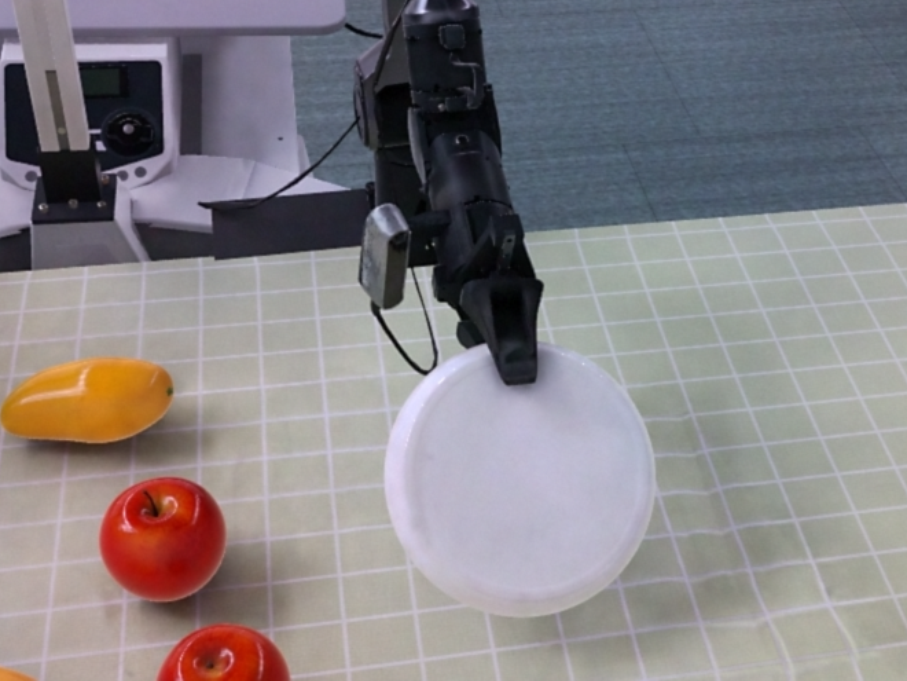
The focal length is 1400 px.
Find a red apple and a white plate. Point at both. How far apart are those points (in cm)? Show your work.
Red apple: pixel (153, 538), depth ≈ 88.9 cm
White plate: pixel (584, 468), depth ≈ 92.2 cm
Difference across the image ≈ 27.7 cm
Depth difference = 92.2 - 88.9 = 3.3 cm
Distance = √(difference across the image² + depth difference²) = √(27.7² + 3.3²) = 27.9 cm
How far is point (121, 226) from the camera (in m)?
1.276
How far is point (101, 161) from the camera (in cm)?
135.7
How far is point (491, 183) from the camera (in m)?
0.992
